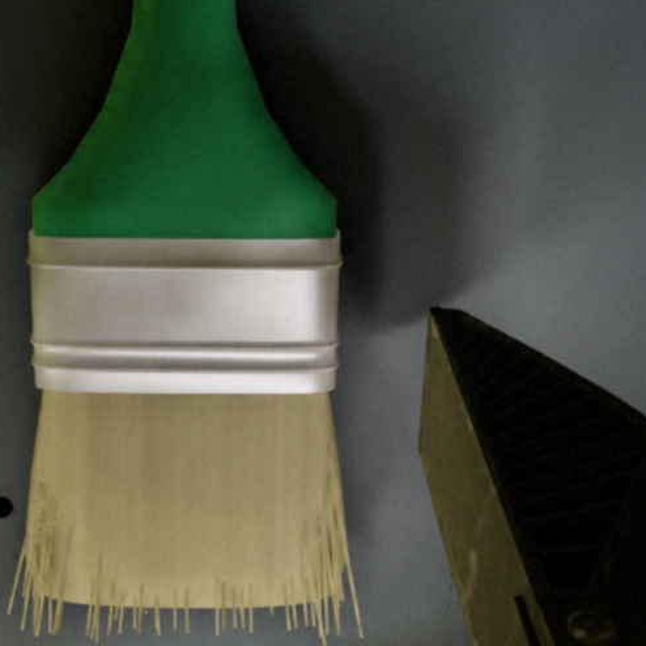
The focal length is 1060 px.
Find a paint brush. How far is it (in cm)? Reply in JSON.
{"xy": [170, 389], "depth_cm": 18.1}
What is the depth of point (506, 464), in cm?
12.9
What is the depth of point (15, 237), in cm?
18.8
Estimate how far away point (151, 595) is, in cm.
18.8
